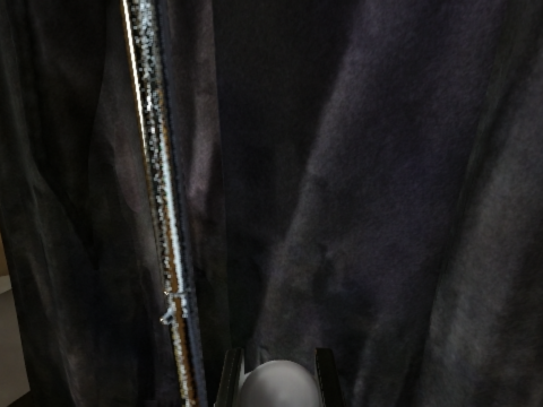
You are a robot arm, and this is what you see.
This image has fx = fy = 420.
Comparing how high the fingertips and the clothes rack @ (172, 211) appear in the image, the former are lower.
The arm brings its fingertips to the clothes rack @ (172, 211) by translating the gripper 6.7 centimetres to the left, 2.4 centimetres up and 12.0 centimetres forward.
